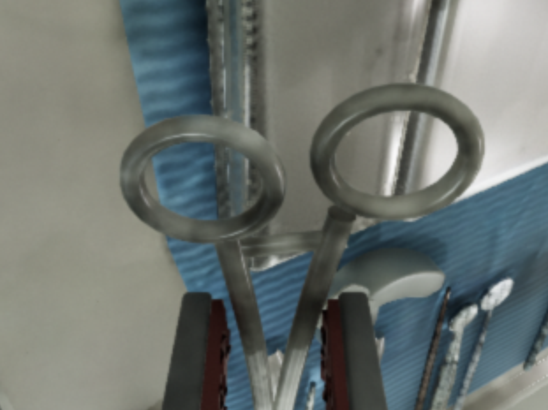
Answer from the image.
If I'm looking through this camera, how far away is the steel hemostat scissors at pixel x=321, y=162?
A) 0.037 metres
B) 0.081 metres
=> B)
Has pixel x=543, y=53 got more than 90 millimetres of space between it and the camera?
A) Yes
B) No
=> A)
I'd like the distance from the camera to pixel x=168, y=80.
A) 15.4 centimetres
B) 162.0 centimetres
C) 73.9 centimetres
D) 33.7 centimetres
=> A)
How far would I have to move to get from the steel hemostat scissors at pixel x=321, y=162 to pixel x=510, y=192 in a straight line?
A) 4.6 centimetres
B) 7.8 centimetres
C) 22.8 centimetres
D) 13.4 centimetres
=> C)
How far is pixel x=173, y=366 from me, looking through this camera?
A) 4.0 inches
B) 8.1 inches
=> A)
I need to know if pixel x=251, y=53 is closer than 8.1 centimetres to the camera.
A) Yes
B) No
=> B)
